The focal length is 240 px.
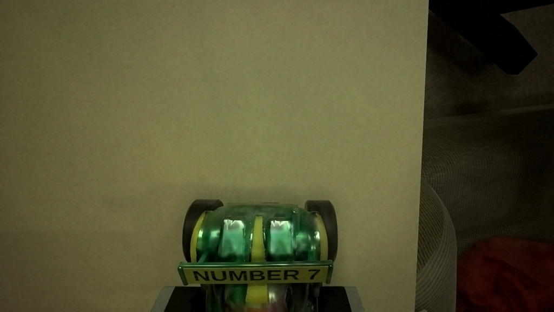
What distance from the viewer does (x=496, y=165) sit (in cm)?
49.3

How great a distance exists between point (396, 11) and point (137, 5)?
0.11 meters

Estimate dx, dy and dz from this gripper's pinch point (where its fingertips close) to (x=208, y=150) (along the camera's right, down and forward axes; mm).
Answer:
(-28, -62, 19)

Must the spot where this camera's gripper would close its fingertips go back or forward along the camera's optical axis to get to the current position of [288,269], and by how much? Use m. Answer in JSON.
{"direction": "back", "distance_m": 0.027}

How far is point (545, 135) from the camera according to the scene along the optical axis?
49.6 cm

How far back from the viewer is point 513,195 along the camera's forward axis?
0.52 m

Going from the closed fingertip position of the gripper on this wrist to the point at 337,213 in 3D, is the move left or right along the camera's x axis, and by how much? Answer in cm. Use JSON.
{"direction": "right", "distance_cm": 4.2}

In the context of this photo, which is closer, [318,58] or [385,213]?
[318,58]

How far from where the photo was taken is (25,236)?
5.67 inches

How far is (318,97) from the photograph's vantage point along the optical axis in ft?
0.38

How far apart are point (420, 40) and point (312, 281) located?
0.11 m

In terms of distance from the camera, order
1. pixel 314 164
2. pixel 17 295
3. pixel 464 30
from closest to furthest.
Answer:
pixel 314 164 < pixel 17 295 < pixel 464 30

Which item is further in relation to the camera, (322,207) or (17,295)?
(17,295)

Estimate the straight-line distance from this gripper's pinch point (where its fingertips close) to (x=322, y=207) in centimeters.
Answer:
4.6

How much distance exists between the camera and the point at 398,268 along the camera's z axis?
0.505ft

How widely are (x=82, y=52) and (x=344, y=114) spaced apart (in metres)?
0.12

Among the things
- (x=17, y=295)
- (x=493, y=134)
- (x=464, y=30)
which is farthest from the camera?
(x=464, y=30)

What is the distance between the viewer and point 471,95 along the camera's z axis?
33.06 inches

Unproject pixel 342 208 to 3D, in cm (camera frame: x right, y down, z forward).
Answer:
(3.7, 3.0, 13.7)

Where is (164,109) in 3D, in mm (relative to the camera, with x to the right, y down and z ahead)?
(-54, -22, 116)

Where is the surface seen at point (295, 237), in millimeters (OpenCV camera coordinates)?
(7, 30, 88)

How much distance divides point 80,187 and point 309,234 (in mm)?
126

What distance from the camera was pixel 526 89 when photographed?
2.735ft

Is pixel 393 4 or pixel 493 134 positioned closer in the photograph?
pixel 393 4

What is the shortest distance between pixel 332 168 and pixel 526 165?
1.961 feet

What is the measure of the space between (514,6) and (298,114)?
25.80 inches

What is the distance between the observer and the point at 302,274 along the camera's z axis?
0.08m
